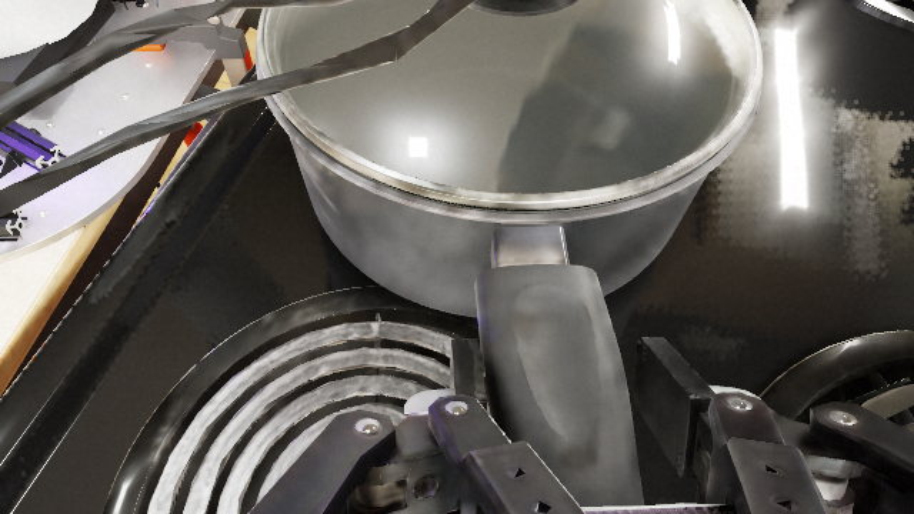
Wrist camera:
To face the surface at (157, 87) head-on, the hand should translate 26.4 centimeters to the left and 8.5 centimeters up.
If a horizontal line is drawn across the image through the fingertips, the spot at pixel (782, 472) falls below it.
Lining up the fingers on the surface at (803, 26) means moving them 20.5 centimeters to the right and 12.2 centimeters up.
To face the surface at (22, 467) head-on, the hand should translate 18.5 centimeters to the left and 5.3 centimeters down.
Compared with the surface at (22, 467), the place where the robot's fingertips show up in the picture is higher.
